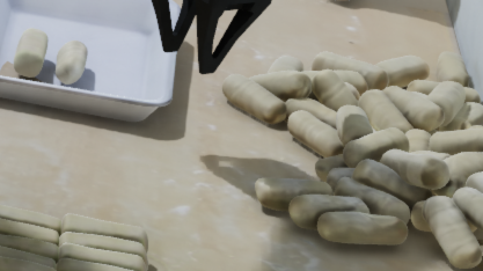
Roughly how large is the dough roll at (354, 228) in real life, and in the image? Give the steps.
Physical span ≈ 7.2 cm
Edges: (317, 228), (407, 228)
Apparent span = 407 − 317 = 90 px
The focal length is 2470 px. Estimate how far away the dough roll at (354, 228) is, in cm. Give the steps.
Depth = focal length × physical span ÷ apparent span = 2470 × 7.2 ÷ 90 = 197.6 cm
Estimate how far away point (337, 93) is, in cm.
210.2
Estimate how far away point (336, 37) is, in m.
2.329
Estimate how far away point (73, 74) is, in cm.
207.2
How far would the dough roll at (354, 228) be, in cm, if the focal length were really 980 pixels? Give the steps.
Depth = focal length × physical span ÷ apparent span = 980 × 7.2 ÷ 90 = 78.4 cm
